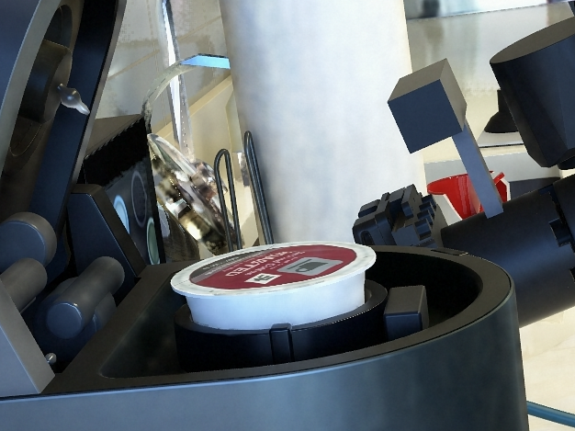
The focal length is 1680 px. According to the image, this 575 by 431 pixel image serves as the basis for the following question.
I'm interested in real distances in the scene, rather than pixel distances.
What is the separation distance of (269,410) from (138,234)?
0.179m

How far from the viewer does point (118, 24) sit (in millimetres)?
450

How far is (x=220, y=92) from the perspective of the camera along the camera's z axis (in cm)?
258.6

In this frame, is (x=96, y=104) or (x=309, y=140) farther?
(x=309, y=140)

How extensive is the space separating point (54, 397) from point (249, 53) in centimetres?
93.8

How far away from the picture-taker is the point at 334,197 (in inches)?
50.67

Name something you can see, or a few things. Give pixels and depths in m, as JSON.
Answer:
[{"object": "paper towel holder", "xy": [223, 210], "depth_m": 1.366}, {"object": "power cable", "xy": [541, 413], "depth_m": 1.031}]

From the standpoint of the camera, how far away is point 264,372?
0.359 m

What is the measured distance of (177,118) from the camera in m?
2.021

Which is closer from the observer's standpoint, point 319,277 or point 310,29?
point 319,277

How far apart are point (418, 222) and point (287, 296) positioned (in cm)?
36.3

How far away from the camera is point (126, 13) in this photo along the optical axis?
6.916ft

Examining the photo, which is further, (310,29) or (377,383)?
(310,29)

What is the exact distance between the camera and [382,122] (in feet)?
4.235

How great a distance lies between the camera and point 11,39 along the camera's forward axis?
35.9 cm

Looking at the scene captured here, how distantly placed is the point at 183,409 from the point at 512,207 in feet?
1.412

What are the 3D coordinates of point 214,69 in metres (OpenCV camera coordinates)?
(-0.116, -0.233, 2.672)

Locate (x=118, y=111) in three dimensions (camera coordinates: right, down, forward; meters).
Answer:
(-0.202, -0.125, 2.016)
